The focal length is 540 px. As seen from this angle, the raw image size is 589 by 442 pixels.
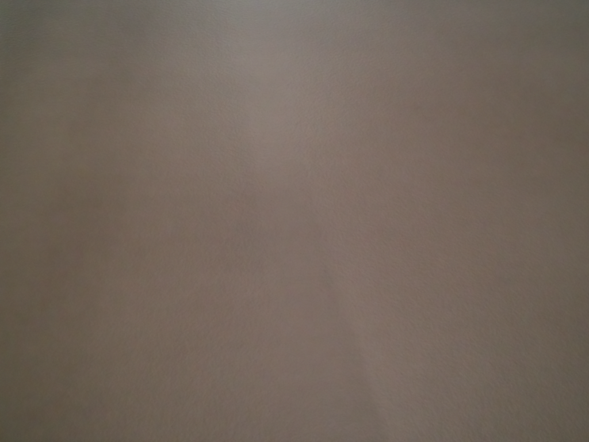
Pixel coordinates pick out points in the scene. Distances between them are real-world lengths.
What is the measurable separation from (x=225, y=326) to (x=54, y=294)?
0.075 metres

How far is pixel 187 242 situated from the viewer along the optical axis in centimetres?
25.2

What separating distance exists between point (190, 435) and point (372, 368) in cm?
7.1

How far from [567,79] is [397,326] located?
0.254m

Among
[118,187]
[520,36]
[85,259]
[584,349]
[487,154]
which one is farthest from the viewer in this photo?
[520,36]

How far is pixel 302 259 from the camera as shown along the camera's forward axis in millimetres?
247

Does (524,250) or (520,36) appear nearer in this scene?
(524,250)

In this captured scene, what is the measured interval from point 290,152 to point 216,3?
21.1 centimetres

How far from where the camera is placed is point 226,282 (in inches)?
9.29

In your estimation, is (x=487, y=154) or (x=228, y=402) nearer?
(x=228, y=402)

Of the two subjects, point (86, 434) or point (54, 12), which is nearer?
point (86, 434)

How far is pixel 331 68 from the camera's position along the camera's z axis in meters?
0.376

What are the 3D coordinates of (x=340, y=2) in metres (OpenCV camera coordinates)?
(0.039, -0.184, 0.457)

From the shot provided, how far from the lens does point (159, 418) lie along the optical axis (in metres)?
0.191

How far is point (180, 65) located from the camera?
14.63 inches

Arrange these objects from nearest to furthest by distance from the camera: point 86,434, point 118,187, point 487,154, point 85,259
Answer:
point 86,434 < point 85,259 < point 118,187 < point 487,154

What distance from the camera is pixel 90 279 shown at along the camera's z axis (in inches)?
9.24

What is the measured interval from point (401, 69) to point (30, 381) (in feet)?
0.971

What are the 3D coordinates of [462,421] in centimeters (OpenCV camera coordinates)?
(6.0, 7.2, 19.3)

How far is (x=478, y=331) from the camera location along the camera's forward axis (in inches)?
8.72

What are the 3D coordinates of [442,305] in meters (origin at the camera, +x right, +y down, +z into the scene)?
(0.063, 0.036, 0.230)

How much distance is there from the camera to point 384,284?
0.238 meters

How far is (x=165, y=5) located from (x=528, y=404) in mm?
394
